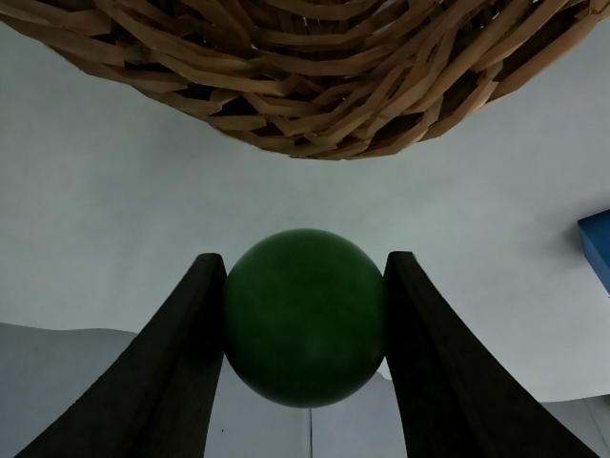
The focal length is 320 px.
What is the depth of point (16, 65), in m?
0.111
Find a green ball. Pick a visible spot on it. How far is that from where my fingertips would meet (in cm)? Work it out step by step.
Where the fingertips would meet: pixel (304, 281), depth ≈ 9.4 cm
Green ball: pixel (292, 307), depth ≈ 6.4 cm
Ahead = object depth - fingertip depth = 6.4 - 9.4 = -3.0 cm
Right of the fingertips ≈ -0.3 cm
Down from the fingertips ≈ 0.0 cm
Distance = sqrt(ahead^2 + right^2 + down^2) = sqrt((-3.0)^2 + (-0.3)^2 + 0.0^2) = 3.0 cm
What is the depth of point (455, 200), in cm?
17.2
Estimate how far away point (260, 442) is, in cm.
35.6
